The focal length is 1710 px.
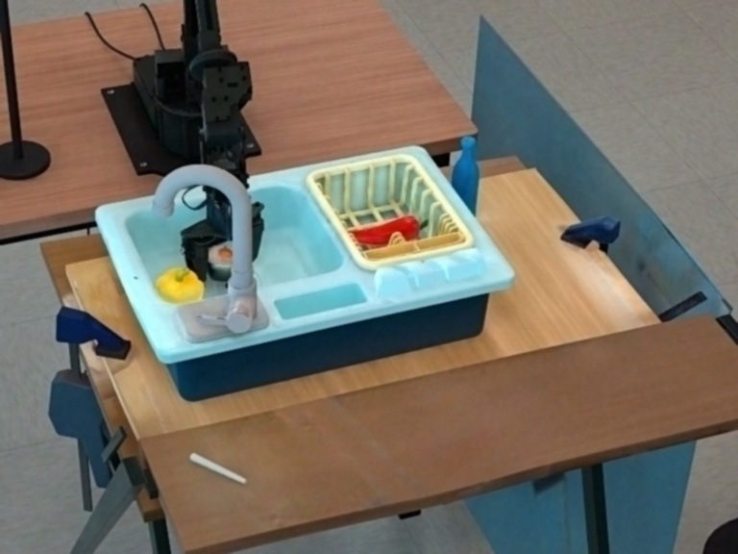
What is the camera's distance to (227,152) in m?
1.75

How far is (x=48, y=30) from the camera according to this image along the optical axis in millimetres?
2344

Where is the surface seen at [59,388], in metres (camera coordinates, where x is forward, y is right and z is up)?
(1.823, -0.330, -0.118)

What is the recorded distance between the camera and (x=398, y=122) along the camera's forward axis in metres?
2.20

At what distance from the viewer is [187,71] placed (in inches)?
81.10

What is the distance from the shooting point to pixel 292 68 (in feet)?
7.51

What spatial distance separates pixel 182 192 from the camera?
1876 mm

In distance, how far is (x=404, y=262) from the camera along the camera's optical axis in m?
1.78

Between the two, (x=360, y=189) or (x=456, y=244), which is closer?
(x=456, y=244)

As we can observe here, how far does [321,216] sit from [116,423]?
32.1 cm

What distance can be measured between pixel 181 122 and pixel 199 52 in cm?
30.2

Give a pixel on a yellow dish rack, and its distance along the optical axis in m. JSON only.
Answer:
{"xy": [425, 252], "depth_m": 1.795}

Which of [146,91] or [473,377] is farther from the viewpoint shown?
[146,91]

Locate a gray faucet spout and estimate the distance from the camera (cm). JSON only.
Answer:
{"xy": [179, 181], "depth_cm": 159.8}

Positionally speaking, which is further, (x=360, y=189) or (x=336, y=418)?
(x=360, y=189)

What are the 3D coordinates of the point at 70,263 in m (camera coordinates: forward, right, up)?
(1.924, -0.335, 0.016)

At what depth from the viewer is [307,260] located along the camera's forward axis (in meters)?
1.88

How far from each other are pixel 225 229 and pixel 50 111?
507mm

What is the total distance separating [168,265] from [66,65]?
519mm
